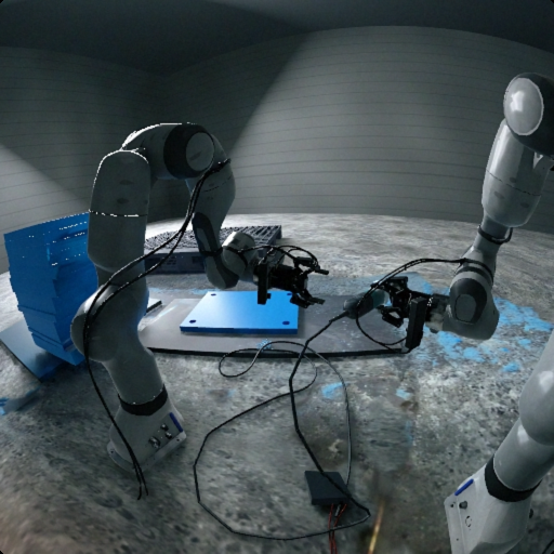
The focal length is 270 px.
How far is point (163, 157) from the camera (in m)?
0.38
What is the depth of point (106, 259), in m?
0.38
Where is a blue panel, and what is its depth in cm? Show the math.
Pixel: (247, 313)
Edges: (190, 312), (298, 312)
Apparent size = 298 - 190 = 108 px
Real size ≈ 46.3 cm
Depth = focal length · real size / apparent size = 270 · 46.3 / 108 = 115.8 cm
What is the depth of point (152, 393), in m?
0.49
